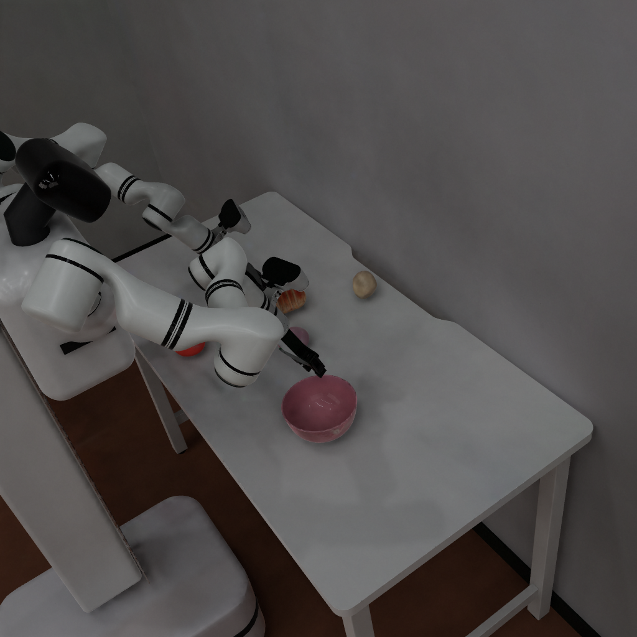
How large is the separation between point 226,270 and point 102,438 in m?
1.604

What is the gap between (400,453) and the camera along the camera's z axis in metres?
1.392

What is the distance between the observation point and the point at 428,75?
4.341 ft

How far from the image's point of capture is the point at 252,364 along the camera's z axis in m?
1.011

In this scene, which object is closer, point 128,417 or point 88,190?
point 88,190

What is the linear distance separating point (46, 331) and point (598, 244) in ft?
2.879

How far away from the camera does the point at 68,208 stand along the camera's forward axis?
3.600 feet

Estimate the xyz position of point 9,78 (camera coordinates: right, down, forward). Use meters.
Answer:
(-1.115, -0.868, 2.644)

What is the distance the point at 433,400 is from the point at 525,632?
77.6cm

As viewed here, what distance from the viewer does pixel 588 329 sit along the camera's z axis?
50.11 inches

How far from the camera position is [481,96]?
4.037ft

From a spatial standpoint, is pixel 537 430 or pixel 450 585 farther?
pixel 450 585

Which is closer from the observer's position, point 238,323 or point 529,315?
point 238,323

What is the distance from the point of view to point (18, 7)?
2.548 m

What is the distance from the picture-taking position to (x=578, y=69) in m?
1.035

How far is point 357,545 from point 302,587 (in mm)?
842

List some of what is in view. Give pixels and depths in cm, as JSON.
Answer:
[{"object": "beige lumpy ball", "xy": [367, 282], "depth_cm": 171.8}, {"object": "pink bowl", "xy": [318, 397], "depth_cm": 149.3}]

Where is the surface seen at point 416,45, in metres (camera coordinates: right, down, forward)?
(0.176, -0.489, 1.313)
